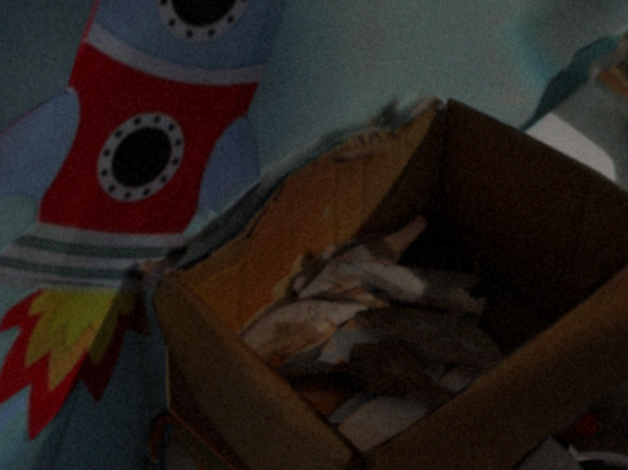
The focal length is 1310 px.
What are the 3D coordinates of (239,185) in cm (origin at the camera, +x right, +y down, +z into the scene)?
(-5.3, -3.6, 94.1)

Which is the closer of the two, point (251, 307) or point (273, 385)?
point (273, 385)

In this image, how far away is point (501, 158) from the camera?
0.99 meters

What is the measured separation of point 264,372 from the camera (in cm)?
80.7

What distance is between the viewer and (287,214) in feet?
3.18

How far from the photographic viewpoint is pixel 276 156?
0.97 metres

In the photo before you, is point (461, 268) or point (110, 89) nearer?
point (110, 89)

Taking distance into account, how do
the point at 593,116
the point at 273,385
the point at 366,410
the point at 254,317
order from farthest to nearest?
the point at 593,116
the point at 254,317
the point at 366,410
the point at 273,385

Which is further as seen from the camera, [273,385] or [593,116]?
[593,116]

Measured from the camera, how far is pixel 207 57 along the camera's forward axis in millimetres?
861

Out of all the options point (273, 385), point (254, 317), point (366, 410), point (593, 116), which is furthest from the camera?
point (593, 116)

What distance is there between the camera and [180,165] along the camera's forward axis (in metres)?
0.89

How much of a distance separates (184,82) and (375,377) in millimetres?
256

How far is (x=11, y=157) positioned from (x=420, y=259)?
40.5 cm

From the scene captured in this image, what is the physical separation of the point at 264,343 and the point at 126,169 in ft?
0.65

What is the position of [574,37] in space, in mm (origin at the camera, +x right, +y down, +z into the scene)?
(239, -182, 1204)

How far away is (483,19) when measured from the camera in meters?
1.08

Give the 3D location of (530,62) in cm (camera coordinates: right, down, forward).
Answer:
(19.2, -15.4, 116.8)

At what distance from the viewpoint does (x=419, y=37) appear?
1.03 meters

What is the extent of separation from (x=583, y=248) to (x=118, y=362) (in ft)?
1.15

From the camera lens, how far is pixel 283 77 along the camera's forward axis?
933 mm

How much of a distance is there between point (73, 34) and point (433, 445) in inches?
12.94

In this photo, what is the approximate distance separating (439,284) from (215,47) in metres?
0.27
